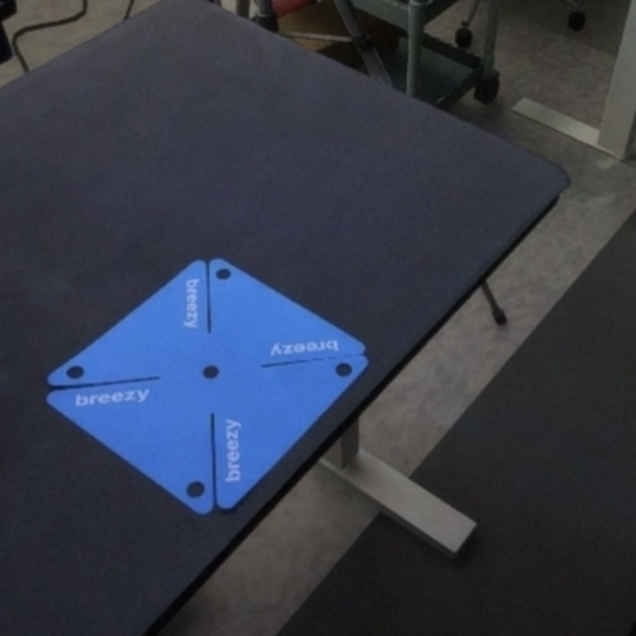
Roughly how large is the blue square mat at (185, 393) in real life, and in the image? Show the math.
Real span ≈ 20.8 cm
Endpoints: (124, 459), (280, 294)
Span in pixels = √((280 - 124)² + (459 - 294)²) = 227 px
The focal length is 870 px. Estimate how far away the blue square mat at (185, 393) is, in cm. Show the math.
Distance = focal length × real span / span in pixels = 870 × 20.8 / 227 = 79.7 cm
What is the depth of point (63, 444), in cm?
70.9
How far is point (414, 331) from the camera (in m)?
0.799
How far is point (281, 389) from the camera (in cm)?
75.1
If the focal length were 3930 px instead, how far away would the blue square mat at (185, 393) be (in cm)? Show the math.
Distance = focal length × real span / span in pixels = 3930 × 20.8 / 227 = 360.1 cm
